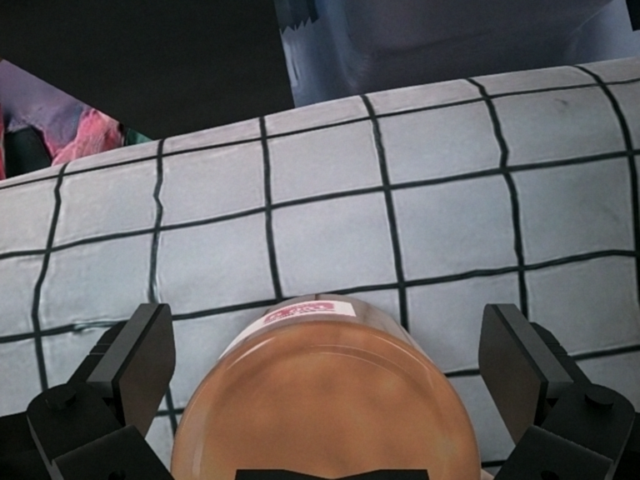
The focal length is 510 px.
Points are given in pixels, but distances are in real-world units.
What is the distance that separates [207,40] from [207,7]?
3.9cm

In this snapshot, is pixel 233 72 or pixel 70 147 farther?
pixel 70 147

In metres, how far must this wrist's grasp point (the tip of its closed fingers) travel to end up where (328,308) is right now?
0.012

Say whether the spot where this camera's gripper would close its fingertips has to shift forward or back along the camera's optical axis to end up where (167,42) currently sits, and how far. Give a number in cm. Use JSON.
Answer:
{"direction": "forward", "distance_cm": 13.9}

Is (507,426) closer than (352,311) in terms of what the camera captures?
Yes

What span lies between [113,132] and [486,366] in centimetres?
50.6

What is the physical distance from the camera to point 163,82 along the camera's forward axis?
34.6 centimetres

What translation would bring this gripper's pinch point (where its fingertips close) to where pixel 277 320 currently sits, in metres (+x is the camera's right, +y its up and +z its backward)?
(-0.014, 0.000, -0.004)

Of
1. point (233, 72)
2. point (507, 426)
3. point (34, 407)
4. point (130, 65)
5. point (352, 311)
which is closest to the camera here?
point (34, 407)

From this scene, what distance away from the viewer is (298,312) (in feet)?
0.510

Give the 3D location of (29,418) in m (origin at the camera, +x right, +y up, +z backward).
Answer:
(-0.052, -0.032, -0.092)

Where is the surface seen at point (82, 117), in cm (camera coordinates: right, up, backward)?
(-25.2, 13.0, -54.4)

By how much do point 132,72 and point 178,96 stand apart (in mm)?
67

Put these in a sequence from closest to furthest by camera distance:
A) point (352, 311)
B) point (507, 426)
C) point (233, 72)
point (507, 426)
point (352, 311)
point (233, 72)

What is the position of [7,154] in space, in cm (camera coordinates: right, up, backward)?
(-35.1, 9.6, -57.8)

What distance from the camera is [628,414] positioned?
0.093m

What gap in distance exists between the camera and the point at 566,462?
0.076m

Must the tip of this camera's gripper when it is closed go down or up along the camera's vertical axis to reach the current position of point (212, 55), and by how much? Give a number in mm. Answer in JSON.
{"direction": "up", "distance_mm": 139}

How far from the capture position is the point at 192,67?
0.332 meters

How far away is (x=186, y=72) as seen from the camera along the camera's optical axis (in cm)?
33.9

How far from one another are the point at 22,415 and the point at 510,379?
10.5 cm

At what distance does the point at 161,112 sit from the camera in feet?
1.343

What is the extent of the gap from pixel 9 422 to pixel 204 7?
220mm

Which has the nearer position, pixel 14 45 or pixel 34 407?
pixel 34 407

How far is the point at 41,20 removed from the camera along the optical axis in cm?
23.2

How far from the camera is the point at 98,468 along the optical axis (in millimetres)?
74

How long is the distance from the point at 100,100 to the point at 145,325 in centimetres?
27.6
